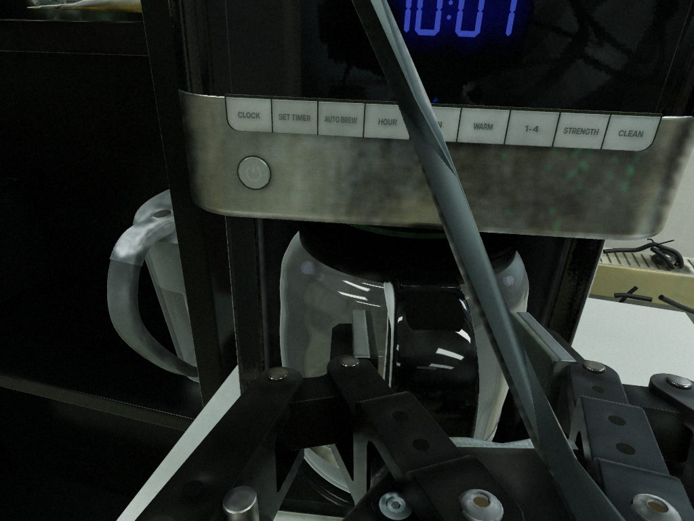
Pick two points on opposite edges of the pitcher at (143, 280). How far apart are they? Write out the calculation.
Actual span: about 15.6 cm
Edges: (135, 223), (156, 364)
Span in pixels = sqrt((156 - 135)^2 + (364 - 223)^2) = 143 px
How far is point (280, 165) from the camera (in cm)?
16.8
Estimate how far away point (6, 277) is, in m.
0.782
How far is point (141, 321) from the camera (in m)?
0.456
